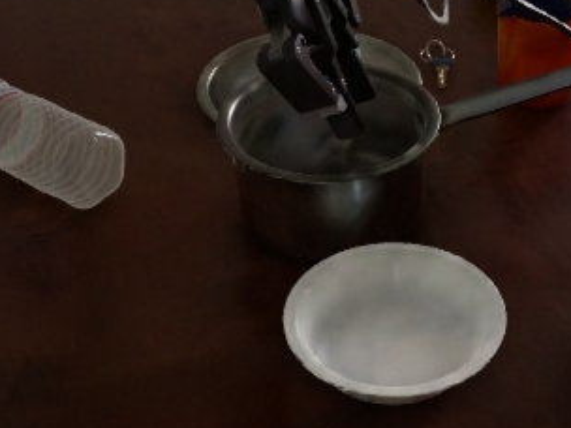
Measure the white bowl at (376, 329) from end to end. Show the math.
Real span ~ 13.4 cm
Endpoints: (284, 322), (505, 322)
Span in pixels = 505 - 284 = 221 px
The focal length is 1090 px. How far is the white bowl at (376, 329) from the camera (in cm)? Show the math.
Distance = focal length * real span / span in pixels = 1090 * 13.4 / 221 = 66.1 cm
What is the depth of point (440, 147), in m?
0.87
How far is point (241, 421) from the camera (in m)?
0.65
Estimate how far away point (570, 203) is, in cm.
80.4
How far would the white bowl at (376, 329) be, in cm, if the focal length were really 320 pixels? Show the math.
Distance = focal length * real span / span in pixels = 320 * 13.4 / 221 = 19.4 cm
